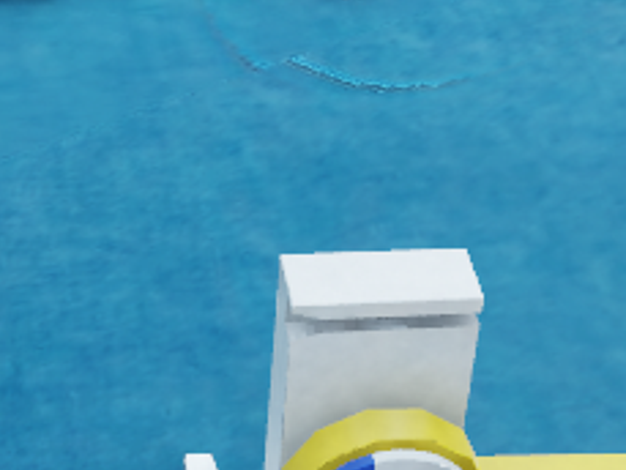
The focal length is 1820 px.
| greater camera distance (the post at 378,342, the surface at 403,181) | the surface at 403,181 |
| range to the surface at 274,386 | 395 millimetres |
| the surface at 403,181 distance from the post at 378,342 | 246 millimetres |
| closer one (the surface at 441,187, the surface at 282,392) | the surface at 282,392 |
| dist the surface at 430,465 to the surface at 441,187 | 248 millimetres |
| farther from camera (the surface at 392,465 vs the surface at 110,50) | the surface at 110,50 |
